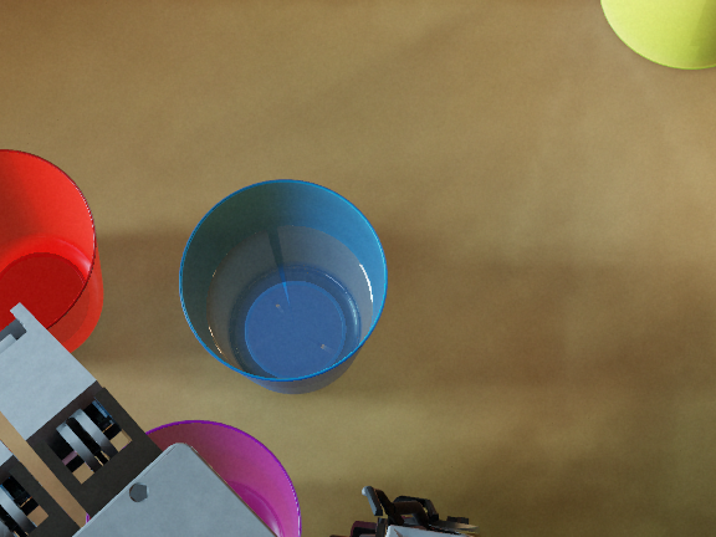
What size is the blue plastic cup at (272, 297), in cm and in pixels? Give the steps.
Actual span ≈ 8.2 cm
Edges: (230, 369), (335, 192)
Apparent span = √((335 - 230)² + (369 - 192)²) = 206 px
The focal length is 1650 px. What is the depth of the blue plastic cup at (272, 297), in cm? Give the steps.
Depth = focal length · actual span / apparent span = 1650 · 8.2 / 206 = 65.7 cm
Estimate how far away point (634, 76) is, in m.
0.715
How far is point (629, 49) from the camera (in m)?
0.718
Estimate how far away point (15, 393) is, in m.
0.485
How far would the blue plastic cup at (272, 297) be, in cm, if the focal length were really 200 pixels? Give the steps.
Depth = focal length · actual span / apparent span = 200 · 8.2 / 206 = 8.0 cm
